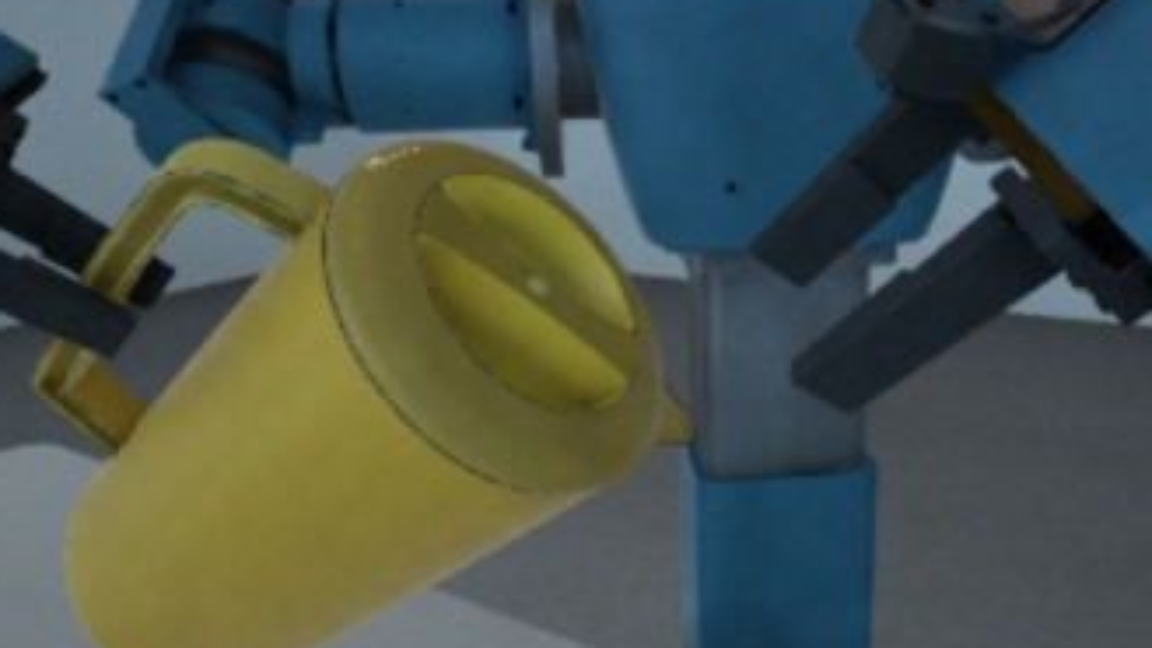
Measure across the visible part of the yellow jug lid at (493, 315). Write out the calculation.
True size ≈ 14.0 cm
Edges: (350, 172), (640, 461)
Apparent size = sqrt((640 - 350)^2 + (461 - 172)^2) = 409 px
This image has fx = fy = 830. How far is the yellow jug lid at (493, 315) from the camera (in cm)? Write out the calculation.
Distance = focal length * true size / apparent size = 830 * 14.0 / 409 = 28.4 cm
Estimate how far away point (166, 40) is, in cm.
51.6
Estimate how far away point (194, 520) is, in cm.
30.6
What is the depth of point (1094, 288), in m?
0.18
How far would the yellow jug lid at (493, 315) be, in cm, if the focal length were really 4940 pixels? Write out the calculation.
Distance = focal length * true size / apparent size = 4940 * 14.0 / 409 = 169.1 cm
